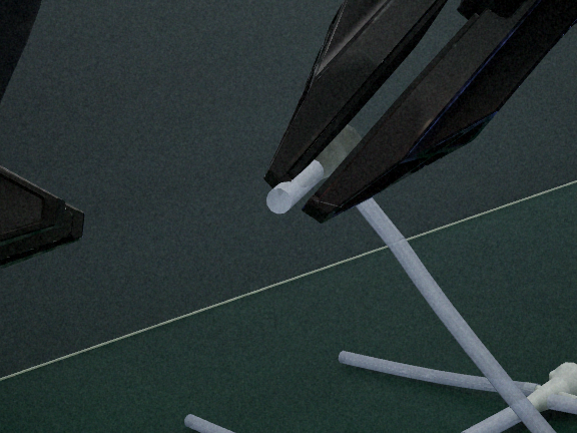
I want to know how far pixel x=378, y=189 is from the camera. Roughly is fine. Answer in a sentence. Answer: The distance between the lens and pixel x=378, y=189 is 46 cm.
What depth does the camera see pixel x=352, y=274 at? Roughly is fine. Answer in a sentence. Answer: The photo places pixel x=352, y=274 at a depth of 77 cm.
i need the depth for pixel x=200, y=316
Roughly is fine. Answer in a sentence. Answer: Measured from the camera, pixel x=200, y=316 is 74 cm away.
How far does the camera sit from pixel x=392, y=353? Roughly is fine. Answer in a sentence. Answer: Looking through the camera, pixel x=392, y=353 is about 69 cm away.
